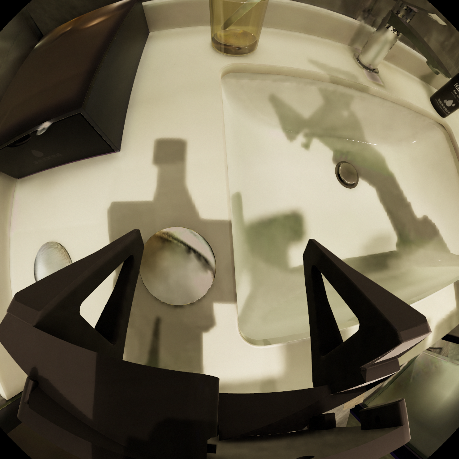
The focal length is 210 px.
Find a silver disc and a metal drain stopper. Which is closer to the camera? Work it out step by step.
Silver disc: pixel (186, 273), depth ~ 17.5 cm
Metal drain stopper: pixel (347, 169), depth ~ 37.8 cm
Depths: 17.5 < 37.8
Closer: silver disc
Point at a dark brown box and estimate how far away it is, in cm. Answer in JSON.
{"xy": [85, 88], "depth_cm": 11.3}
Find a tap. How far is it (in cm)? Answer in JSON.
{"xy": [371, 54], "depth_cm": 20.0}
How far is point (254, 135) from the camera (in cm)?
33.1
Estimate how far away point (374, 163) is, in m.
0.378
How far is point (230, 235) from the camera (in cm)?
18.4
